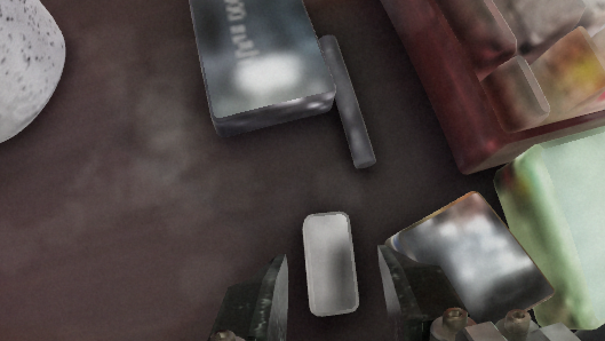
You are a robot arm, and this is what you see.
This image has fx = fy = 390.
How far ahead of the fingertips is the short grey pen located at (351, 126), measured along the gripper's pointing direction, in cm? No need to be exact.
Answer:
Something like 5 cm.
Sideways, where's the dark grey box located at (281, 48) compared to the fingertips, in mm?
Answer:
Estimate: 22 mm left.
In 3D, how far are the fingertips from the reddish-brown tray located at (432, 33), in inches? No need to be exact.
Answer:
Close to 5 in.
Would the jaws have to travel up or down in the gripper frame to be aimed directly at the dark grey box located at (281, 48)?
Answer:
You'd move up.
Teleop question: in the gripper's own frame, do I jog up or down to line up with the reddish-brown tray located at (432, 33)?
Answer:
Move up.
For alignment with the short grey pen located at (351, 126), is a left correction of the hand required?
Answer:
no
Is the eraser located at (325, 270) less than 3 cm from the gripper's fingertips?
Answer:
yes
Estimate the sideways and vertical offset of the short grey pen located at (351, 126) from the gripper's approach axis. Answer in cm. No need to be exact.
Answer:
Go 1 cm right and 4 cm up.
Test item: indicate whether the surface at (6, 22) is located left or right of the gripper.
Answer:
I'd say left.
